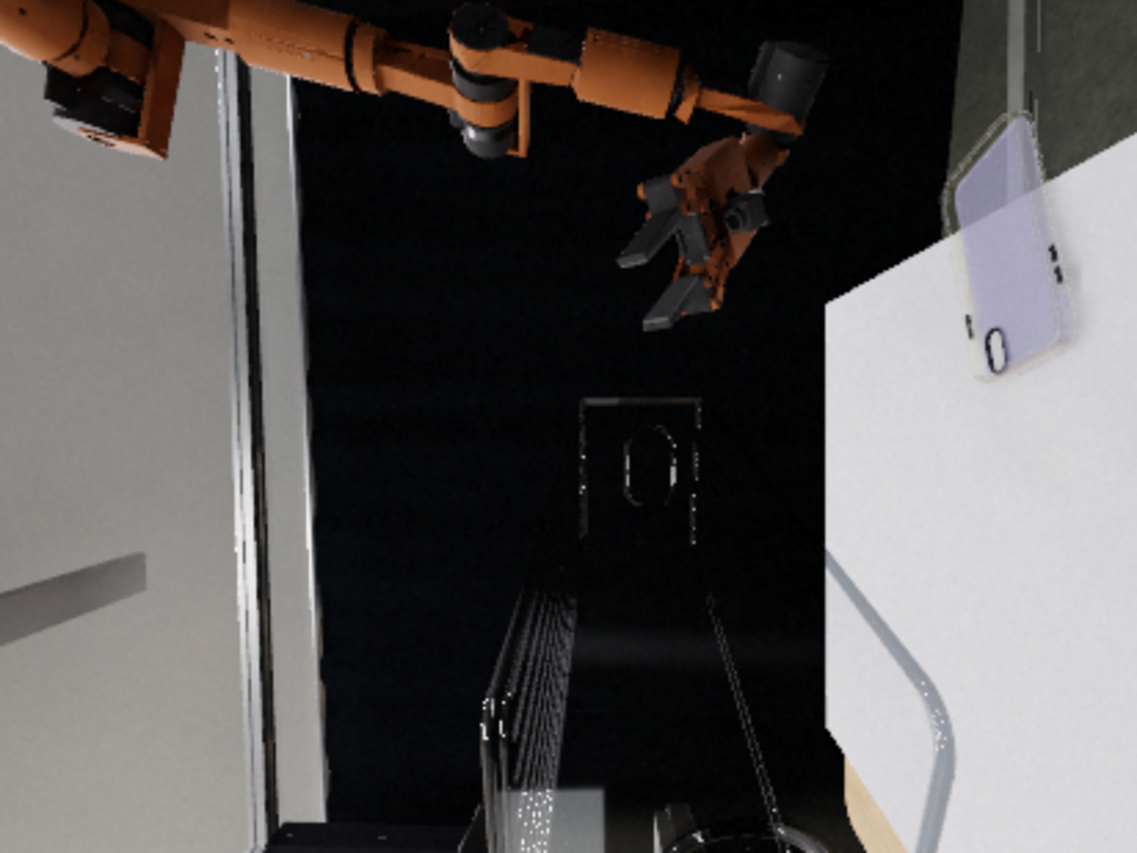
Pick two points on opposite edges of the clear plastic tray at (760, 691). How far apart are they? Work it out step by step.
Real span ~ 7.4 cm
Edge pixels: (491, 677), (929, 677)
Span in pixels = 929 - 491 = 438 px
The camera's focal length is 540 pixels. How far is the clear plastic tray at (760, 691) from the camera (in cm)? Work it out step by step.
Depth = focal length * real span / span in pixels = 540 * 7.4 / 438 = 9.1 cm
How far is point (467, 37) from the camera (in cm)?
50.3
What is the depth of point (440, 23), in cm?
149.3
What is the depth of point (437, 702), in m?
1.61
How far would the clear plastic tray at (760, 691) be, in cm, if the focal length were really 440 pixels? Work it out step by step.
Depth = focal length * real span / span in pixels = 440 * 7.4 / 438 = 7.4 cm
